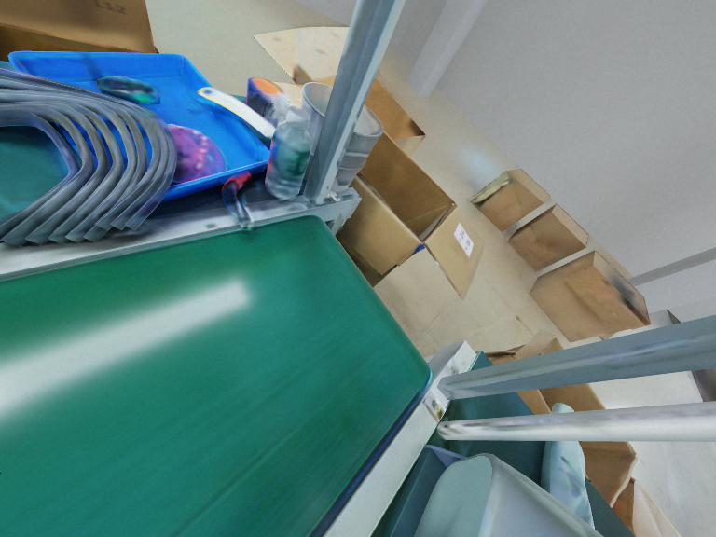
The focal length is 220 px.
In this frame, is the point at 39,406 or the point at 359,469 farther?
the point at 359,469

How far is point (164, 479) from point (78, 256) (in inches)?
10.41

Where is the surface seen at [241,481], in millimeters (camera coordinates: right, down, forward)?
(-122, 223, 236)

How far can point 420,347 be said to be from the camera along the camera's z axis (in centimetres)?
136.0

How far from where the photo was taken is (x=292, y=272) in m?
0.389

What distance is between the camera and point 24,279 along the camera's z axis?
243 millimetres

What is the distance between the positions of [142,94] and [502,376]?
2.476 feet

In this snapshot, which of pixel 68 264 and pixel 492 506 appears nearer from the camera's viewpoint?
pixel 492 506

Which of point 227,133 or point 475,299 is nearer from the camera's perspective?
point 227,133

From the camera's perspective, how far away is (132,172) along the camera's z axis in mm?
295

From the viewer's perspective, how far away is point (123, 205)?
27.7cm

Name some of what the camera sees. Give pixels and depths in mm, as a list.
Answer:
- small clear bottle (287, 172): 400 mm
- grey curved strips (158, 183): 302 mm

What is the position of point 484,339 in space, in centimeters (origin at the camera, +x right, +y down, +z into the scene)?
(92.3, 52.1, 164.4)

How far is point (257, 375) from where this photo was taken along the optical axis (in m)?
0.290

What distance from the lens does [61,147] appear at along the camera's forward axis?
27.5 centimetres

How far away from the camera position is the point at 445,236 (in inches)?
26.67

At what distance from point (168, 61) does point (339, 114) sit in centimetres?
45.4
